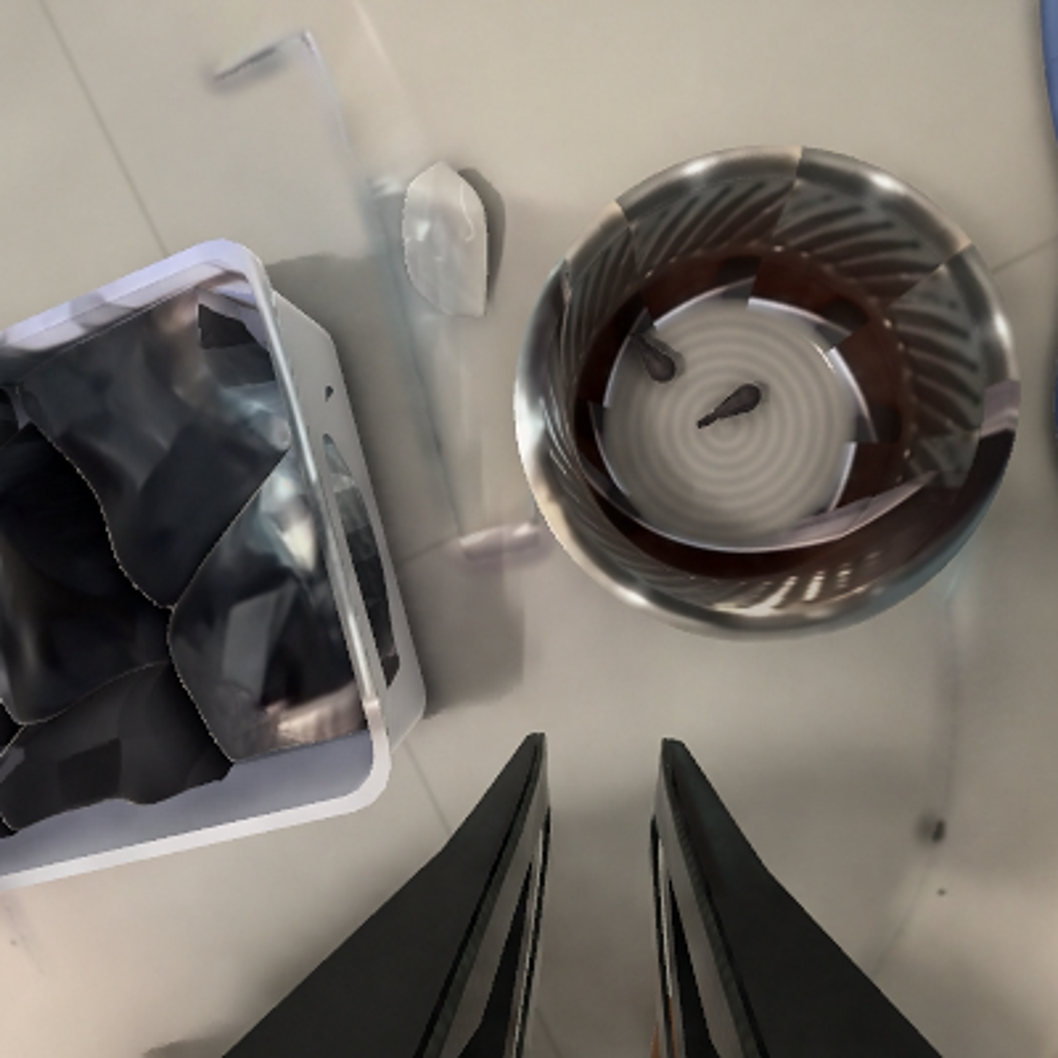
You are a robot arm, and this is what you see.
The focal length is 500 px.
To pick up the steel bowl, how wide is it across, in meters? No need to be exact. -> 0.17
How far apart, point to point, are the black glossy scrap @ column 181, row 427 and the steel bowl @ column 823, row 236, in meters? No need to be exact. -> 0.26
